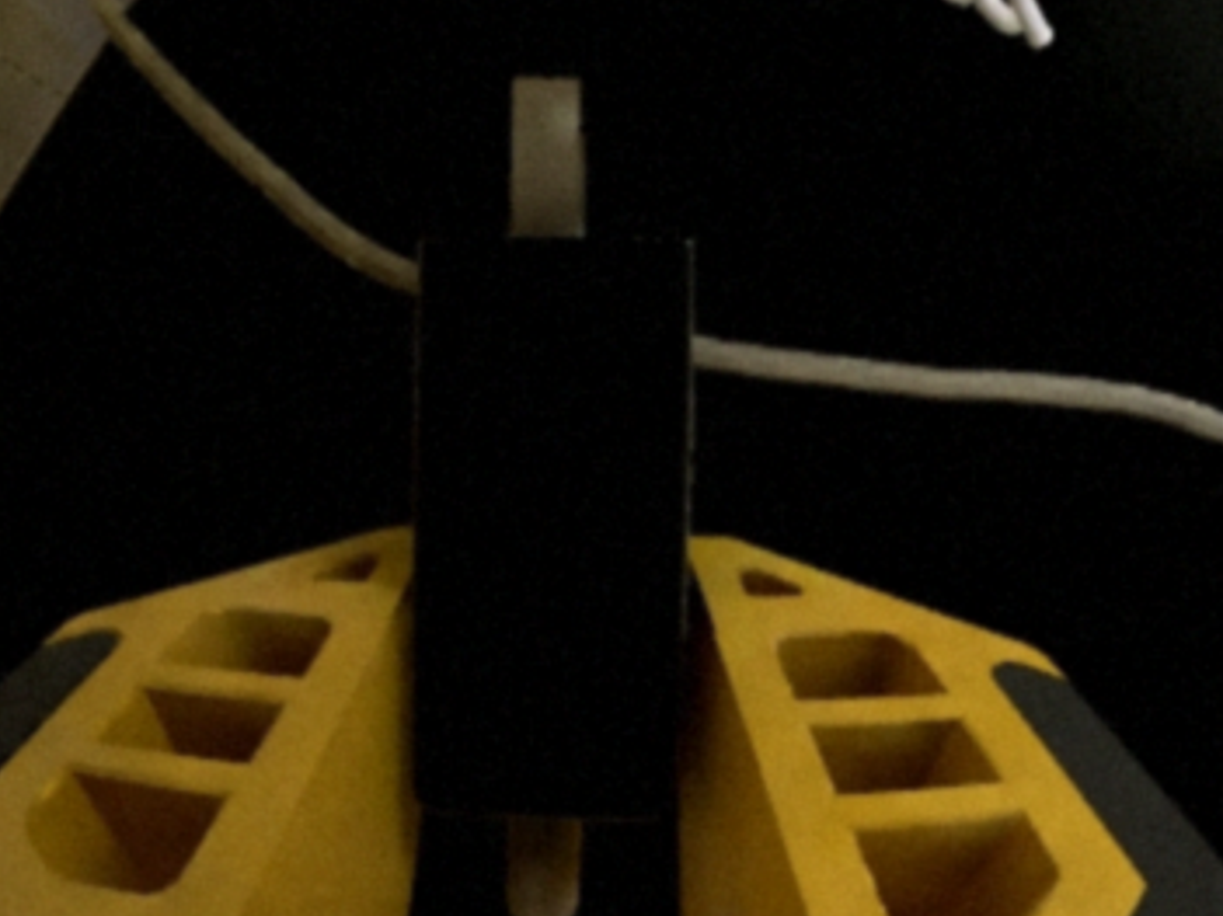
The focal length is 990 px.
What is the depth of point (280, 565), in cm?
8.4
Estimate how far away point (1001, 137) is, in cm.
11.4
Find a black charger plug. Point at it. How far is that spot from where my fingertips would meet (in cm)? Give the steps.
Where the fingertips would meet: pixel (554, 571), depth ≈ 9.7 cm
Black charger plug: pixel (608, 381), depth ≈ 7.6 cm
Ahead = object depth − fingertip depth = 7.6 − 9.7 = -2.1 cm
Right of the fingertips ≈ 0.3 cm
Down from the fingertips ≈ -1.9 cm
Straight-line distance = √(ahead² + right² + down²) = √((-2.1)² + 0.3² + (-1.9)²) = 2.8 cm
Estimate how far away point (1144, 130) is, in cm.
11.3
